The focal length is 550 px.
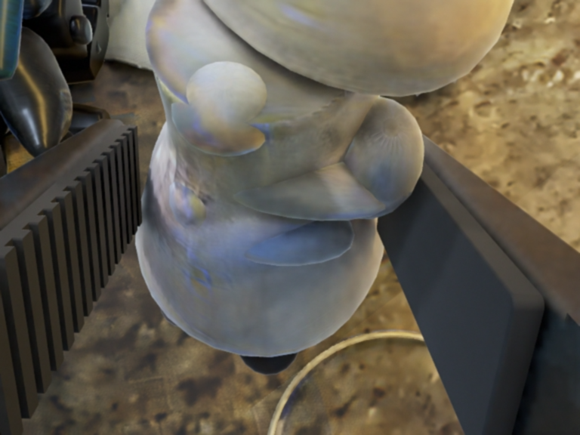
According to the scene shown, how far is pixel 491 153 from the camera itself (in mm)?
259

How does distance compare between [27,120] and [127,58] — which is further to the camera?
[127,58]

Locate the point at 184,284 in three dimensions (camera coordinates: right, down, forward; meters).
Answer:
(-0.021, 0.013, 0.111)

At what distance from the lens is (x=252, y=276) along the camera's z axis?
0.103 meters

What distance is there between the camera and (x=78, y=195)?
75mm

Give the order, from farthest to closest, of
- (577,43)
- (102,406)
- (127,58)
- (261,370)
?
(577,43)
(127,58)
(102,406)
(261,370)

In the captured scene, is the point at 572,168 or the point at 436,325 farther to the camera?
the point at 572,168

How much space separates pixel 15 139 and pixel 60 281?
0.134m

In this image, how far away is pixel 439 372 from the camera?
7.2 cm

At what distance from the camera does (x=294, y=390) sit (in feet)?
0.743

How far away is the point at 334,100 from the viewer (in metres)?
0.066

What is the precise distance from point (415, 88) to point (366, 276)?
0.235ft

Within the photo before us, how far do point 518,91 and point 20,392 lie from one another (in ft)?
0.864

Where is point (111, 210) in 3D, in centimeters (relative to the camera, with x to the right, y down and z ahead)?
(-3.0, -0.1, 9.3)

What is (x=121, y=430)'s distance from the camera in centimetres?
21.8

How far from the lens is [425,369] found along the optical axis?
0.762 feet

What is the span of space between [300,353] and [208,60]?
0.597ft
